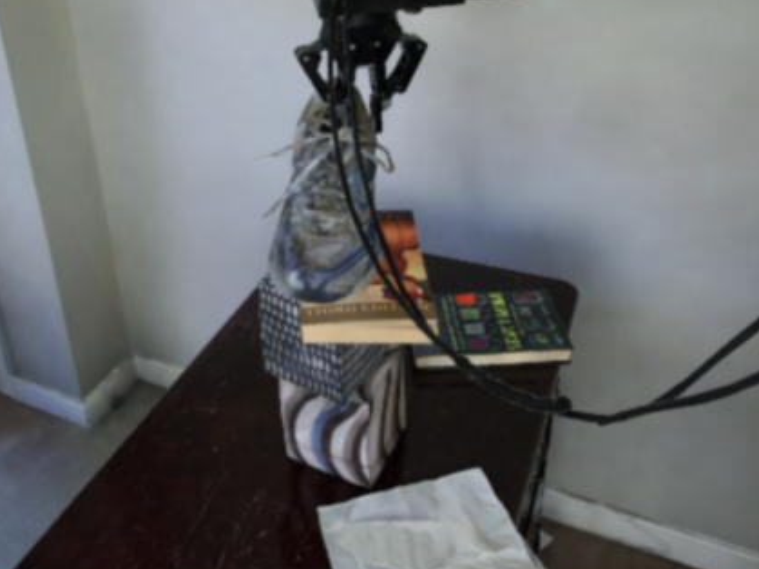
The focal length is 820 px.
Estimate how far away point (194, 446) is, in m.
1.033
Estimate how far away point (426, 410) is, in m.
1.071
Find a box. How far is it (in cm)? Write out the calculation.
Position in the image: (319, 441)
Endpoints: (282, 418), (405, 413)
Size in pixels = sqrt((405 - 282)**2 + (418 - 413)**2) = 123 px
Physical size ~ 15.7 cm
Distance = focal length * physical size / size in pixels = 820 * 15.7 / 123 = 104.7 cm
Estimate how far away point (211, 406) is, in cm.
109.5
